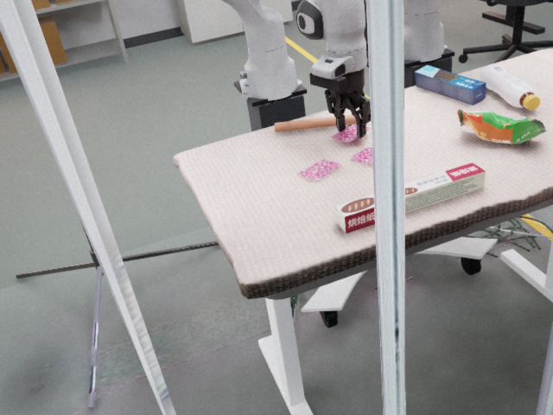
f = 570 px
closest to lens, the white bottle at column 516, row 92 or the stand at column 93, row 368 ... the white bottle
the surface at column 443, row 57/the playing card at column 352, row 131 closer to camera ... the playing card at column 352, row 131
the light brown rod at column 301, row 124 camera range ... 1.5 m
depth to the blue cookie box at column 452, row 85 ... 1.5 m
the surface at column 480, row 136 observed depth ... 1.3 m
